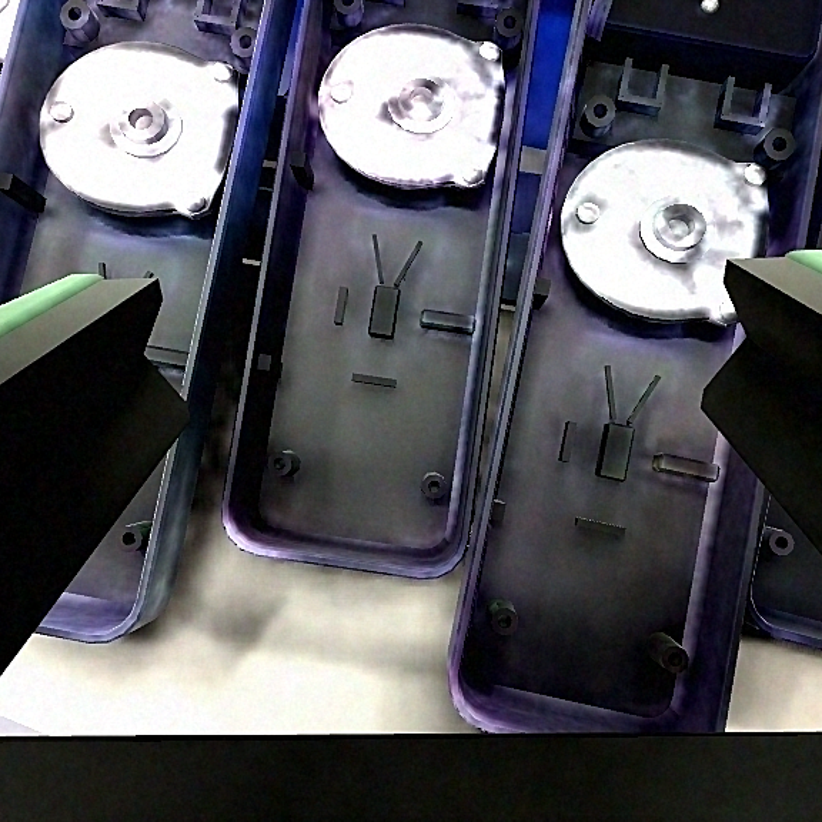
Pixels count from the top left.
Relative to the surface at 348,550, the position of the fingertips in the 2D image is higher.
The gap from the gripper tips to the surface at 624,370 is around 8 centimeters.
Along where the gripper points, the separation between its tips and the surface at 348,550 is 4 centimeters.
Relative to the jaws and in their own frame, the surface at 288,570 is 4 centimeters to the left, 8 centimeters down and 4 centimeters forward.
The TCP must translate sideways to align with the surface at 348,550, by 2 centimeters to the left.
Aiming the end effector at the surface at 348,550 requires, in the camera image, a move down.
